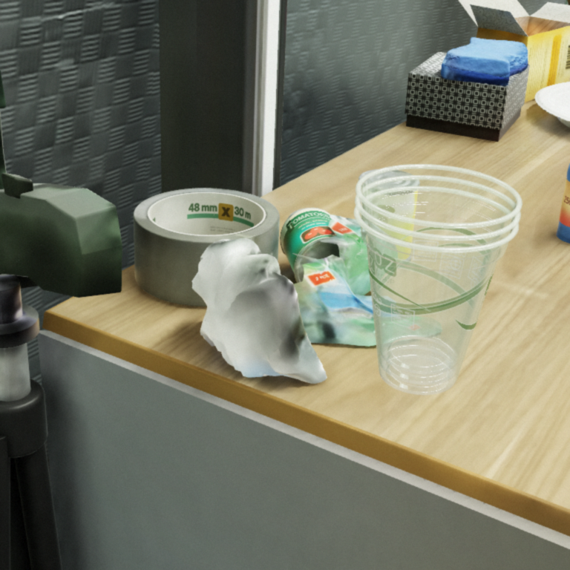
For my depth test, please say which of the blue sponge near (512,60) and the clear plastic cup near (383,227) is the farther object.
the blue sponge
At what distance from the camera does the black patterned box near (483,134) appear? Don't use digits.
one thousand sixty-eight millimetres
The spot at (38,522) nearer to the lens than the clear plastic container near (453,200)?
no
